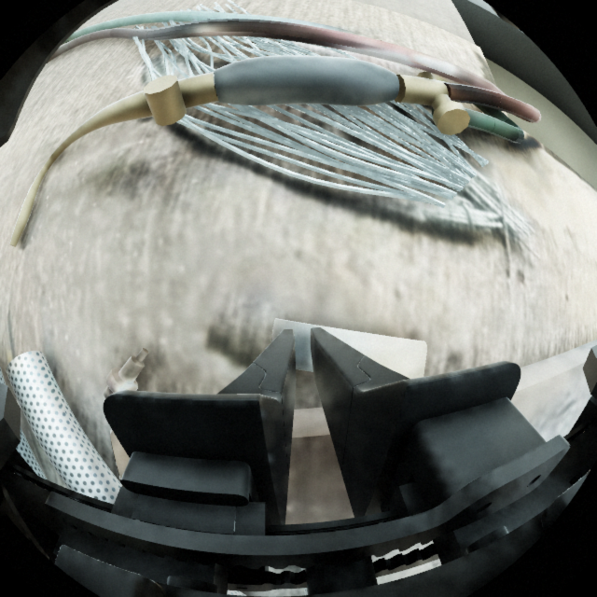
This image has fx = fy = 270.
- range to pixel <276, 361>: 76mm
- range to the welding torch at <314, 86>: 123mm
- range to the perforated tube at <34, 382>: 101mm
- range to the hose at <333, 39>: 126mm
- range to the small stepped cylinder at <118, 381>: 114mm
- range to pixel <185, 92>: 114mm
